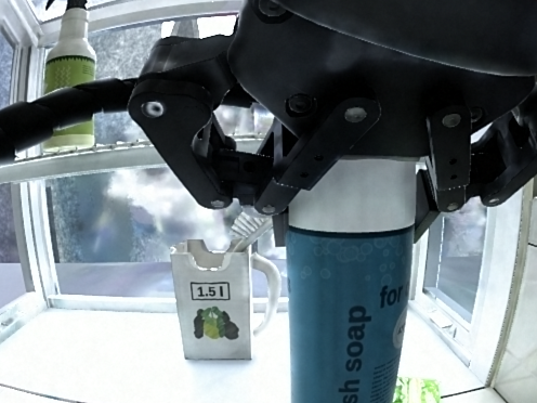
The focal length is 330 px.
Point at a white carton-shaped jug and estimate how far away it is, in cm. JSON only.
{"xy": [215, 327], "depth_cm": 47.7}
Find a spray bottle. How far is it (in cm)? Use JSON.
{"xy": [74, 54], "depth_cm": 28.7}
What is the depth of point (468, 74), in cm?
6.3
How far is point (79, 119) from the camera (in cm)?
7.5
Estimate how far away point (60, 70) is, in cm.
28.4
